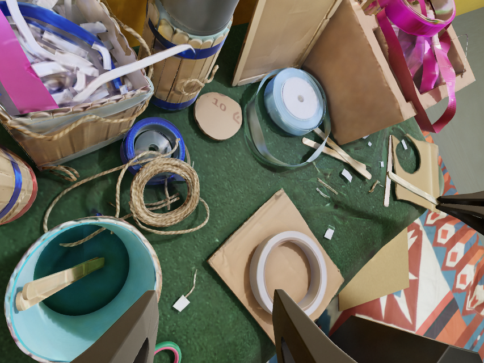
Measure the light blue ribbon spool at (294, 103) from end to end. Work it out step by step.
Physical span ≈ 8.5 cm
Endpoints: (276, 75), (312, 130)
Span in pixels = sqrt((312 - 276)^2 + (130 - 75)^2) = 66 px
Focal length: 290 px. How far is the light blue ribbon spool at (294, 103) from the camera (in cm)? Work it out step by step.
Distance from the camera = focal length * physical span / span in pixels = 290 * 8.5 / 66 = 37.3 cm
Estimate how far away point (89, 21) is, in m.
0.21
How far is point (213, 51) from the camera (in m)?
0.24
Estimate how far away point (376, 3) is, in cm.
37.8
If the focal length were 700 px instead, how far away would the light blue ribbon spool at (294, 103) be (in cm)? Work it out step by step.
Distance from the camera = focal length * physical span / span in pixels = 700 * 8.5 / 66 = 90.2 cm
